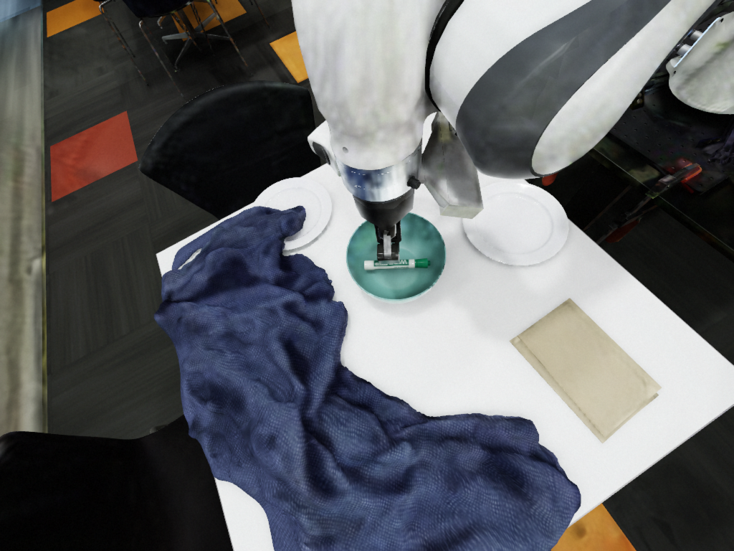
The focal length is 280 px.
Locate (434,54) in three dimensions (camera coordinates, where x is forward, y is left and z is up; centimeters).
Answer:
(19.4, -4.6, 15.3)

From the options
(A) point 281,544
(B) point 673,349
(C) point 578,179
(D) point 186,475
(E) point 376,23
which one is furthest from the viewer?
(C) point 578,179

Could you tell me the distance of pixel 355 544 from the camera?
1.103 ft

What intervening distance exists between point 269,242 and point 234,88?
0.466 meters

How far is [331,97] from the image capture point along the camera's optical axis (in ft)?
0.636

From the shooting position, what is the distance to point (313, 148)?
316mm

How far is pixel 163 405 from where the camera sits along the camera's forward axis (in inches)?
48.20

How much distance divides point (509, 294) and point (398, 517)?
0.367 m

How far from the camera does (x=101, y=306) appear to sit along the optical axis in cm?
146.9

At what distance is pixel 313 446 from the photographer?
355mm

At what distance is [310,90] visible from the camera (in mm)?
1928

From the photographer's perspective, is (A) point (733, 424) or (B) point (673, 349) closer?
(B) point (673, 349)

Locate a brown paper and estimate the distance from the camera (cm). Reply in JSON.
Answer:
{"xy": [585, 369], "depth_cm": 42.7}

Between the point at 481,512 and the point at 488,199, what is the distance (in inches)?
19.89

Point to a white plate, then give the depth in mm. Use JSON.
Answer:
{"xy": [517, 239], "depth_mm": 526}

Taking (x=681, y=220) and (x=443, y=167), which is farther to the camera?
(x=681, y=220)

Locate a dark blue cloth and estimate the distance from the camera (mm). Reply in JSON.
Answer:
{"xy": [267, 323], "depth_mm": 479}

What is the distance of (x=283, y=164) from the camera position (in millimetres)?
898

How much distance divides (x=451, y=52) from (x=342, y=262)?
40.8cm

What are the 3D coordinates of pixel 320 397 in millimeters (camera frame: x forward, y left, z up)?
(407, 67, -177)
